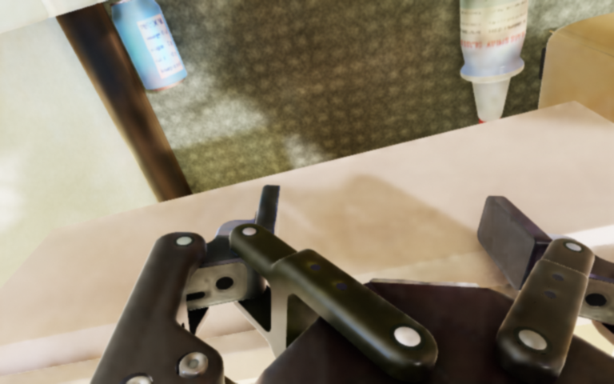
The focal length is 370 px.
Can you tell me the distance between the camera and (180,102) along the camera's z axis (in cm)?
62.4

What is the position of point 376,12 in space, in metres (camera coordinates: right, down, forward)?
(0.101, -0.263, 0.549)

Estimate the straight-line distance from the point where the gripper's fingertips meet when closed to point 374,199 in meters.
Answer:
0.040

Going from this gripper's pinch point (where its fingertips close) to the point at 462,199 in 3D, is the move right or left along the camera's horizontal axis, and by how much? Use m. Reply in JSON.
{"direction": "right", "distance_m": 0.048}

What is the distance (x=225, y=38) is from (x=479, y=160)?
0.471 meters

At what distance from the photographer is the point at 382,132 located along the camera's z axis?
653 mm

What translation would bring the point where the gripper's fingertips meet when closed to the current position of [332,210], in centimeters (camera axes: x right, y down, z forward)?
(-1.7, 0.8, 4.2)

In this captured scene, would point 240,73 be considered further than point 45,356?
Yes

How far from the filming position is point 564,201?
0.563 ft

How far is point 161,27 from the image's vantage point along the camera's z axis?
0.519 m

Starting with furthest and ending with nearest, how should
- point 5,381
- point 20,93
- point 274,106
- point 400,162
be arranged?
point 274,106
point 20,93
point 400,162
point 5,381

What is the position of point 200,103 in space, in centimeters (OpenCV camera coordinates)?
(-17.8, -14.8, 62.6)

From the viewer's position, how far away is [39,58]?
1.379ft

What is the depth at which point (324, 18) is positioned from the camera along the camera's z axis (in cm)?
55.4

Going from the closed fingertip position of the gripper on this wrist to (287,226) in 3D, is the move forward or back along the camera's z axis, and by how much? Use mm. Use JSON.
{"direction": "forward", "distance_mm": 42}

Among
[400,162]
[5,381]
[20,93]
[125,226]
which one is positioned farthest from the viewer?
[20,93]

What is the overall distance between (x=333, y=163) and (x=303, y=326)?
0.549 feet

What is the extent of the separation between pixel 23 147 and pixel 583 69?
23.09 inches

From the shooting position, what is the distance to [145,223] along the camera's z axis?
26.2 cm

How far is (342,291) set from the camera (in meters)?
0.083

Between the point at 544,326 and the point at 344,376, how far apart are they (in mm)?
43

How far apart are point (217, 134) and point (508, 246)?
0.580 metres

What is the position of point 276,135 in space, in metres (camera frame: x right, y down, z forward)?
(-0.054, -0.099, 0.657)

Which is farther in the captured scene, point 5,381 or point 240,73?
point 240,73

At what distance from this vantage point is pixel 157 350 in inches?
2.86

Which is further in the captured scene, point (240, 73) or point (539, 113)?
point (240, 73)

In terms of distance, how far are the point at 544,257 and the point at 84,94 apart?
537 millimetres
